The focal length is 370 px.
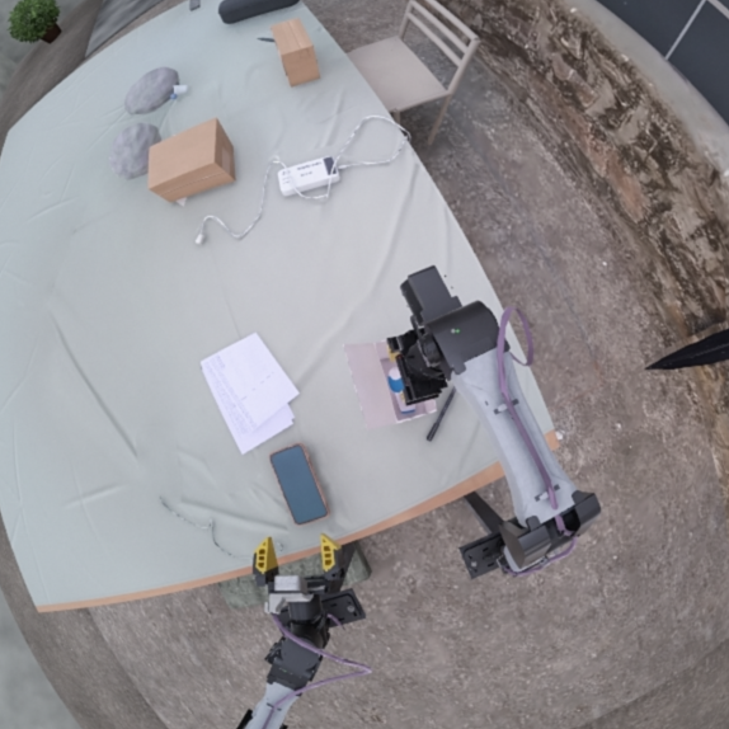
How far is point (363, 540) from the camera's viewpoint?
49.23 inches

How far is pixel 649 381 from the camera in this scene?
1.10 m

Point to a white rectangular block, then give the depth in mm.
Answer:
(313, 170), 831 mm

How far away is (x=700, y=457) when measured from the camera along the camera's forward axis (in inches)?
40.38

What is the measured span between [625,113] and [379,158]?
84.5cm

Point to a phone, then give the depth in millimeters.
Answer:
(300, 501), 712 millimeters

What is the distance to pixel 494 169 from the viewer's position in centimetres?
128.6

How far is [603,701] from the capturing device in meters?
0.95

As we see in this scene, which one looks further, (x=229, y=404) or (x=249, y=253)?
(x=249, y=253)

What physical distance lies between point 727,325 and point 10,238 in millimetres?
2668

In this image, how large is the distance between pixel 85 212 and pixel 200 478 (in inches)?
38.35

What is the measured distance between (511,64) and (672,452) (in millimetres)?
1717

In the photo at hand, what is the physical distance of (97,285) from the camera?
0.89 m

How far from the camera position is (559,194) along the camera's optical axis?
123.3 centimetres

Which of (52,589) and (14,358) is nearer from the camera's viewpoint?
(52,589)

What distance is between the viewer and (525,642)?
3.573 ft

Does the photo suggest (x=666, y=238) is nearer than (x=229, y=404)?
No

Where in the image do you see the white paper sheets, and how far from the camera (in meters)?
(255, 380), 0.792 meters

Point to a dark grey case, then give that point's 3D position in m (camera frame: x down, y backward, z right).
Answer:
(227,10), at (-1.433, -0.953, -0.570)

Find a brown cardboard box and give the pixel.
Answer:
(214, 161)

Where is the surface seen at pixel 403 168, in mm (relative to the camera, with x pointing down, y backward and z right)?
(-494, -845, 93)

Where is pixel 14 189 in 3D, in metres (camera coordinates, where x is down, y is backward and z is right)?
(-0.828, -1.057, -1.644)
